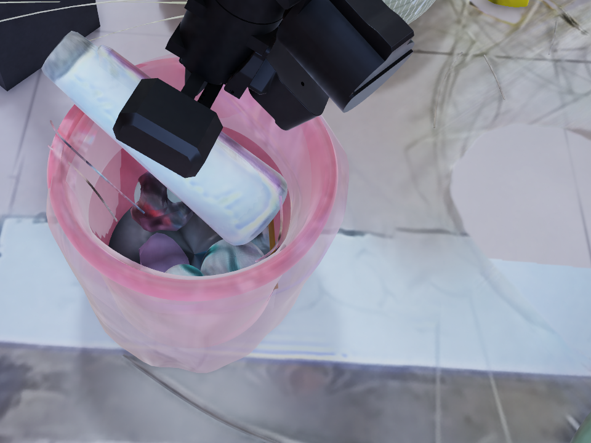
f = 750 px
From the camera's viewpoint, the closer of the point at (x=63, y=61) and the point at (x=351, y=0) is the point at (x=351, y=0).
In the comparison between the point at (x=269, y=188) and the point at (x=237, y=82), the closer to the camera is the point at (x=237, y=82).
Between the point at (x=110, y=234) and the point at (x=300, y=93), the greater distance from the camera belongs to the point at (x=110, y=234).
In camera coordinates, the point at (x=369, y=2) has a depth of 411 mm.
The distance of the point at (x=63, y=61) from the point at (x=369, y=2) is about 254 mm.
